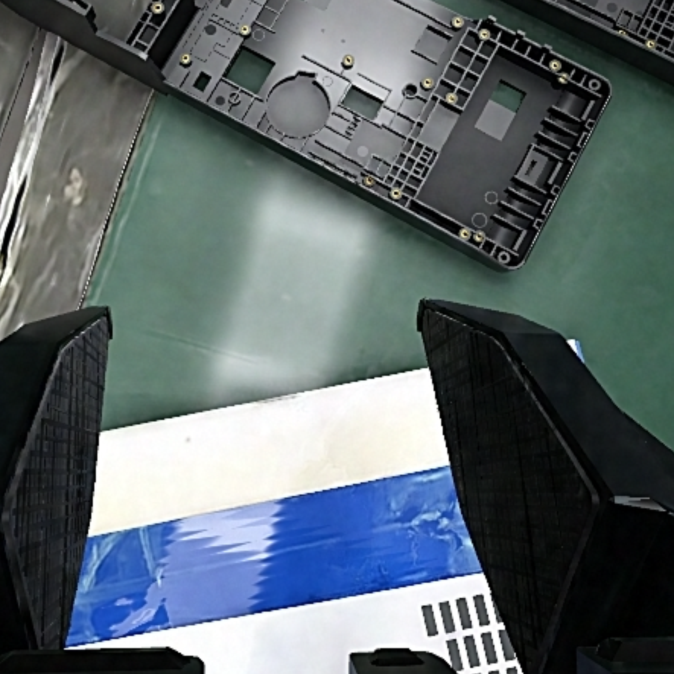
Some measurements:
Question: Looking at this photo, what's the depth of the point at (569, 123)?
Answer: 9.8 in.

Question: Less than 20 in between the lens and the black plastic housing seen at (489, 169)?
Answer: Yes.

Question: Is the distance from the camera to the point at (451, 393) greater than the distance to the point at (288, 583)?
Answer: No.

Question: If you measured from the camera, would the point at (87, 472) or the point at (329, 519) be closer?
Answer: The point at (87, 472).

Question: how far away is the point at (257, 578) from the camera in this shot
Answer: 8.8 in.

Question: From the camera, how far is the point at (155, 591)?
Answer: 8.6 in.

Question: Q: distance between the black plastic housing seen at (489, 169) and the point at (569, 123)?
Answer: 1.3 in.

